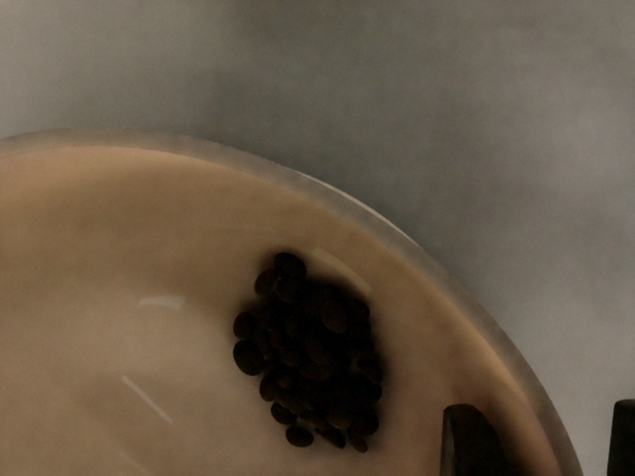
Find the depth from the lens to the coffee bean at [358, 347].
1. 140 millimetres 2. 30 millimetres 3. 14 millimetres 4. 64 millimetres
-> 1
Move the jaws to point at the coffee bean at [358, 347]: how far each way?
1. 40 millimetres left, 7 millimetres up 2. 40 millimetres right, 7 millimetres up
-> 1
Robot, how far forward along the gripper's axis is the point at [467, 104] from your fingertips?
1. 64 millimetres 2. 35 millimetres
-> 2
